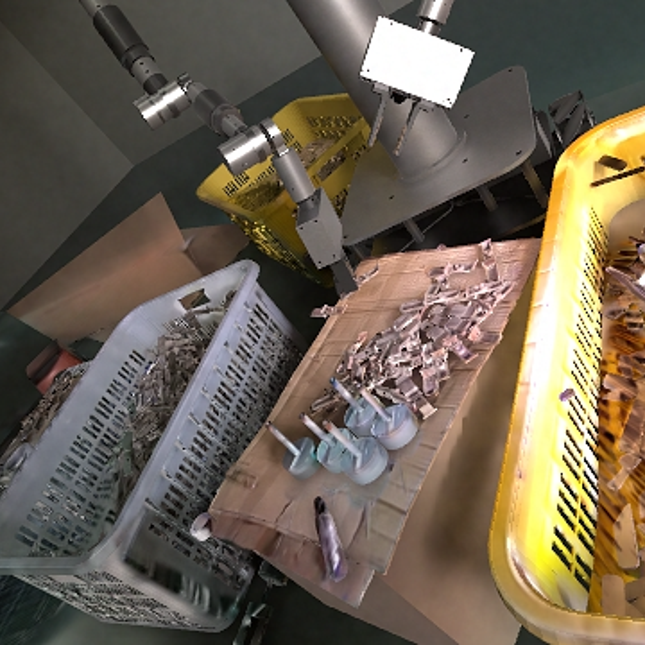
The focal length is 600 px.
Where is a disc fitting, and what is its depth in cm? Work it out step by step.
Position in the image: (362, 455)
Endpoints: (324, 420), (379, 475)
Apparent size = sqrt((379 - 324)^2 + (475 - 420)^2) = 78 px
Real size: about 10.1 cm
Distance from the camera = focal length * real size / apparent size = 600 * 10.1 / 78 = 77.7 cm
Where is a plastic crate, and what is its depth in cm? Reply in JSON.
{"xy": [172, 421], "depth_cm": 118.0}
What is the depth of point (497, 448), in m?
0.859
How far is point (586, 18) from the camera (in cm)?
217.6
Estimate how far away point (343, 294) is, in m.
1.131
